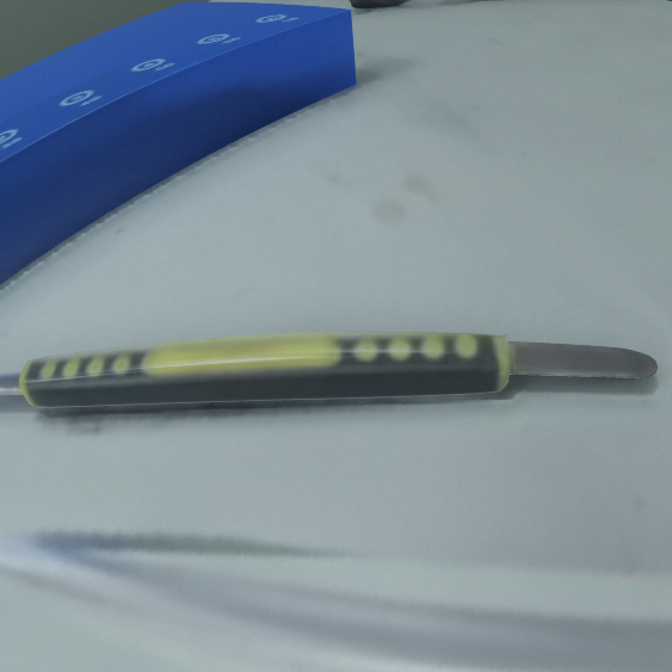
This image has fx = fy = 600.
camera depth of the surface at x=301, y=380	85 mm.
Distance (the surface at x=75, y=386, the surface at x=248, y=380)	28 mm.
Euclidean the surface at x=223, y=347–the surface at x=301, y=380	13 mm.
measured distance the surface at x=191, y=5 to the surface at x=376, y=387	198 mm.
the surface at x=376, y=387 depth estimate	85 mm.
